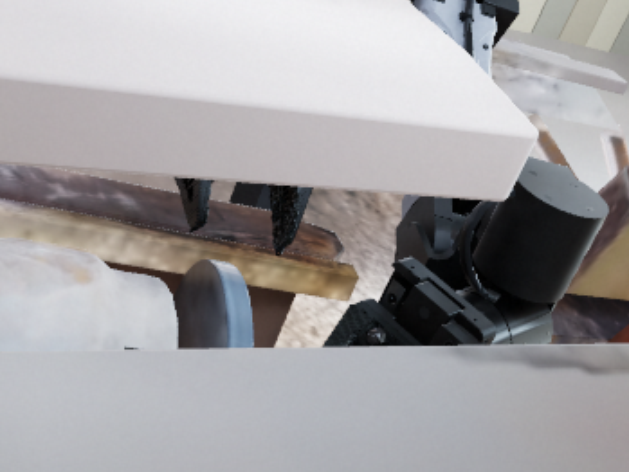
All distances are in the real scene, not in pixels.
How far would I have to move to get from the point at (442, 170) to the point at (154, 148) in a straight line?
9 cm

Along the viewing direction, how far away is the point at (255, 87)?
32 cm

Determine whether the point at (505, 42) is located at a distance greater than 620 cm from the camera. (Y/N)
N

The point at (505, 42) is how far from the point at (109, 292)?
201 cm

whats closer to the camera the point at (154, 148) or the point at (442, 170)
The point at (154, 148)

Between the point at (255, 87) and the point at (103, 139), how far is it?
5 cm

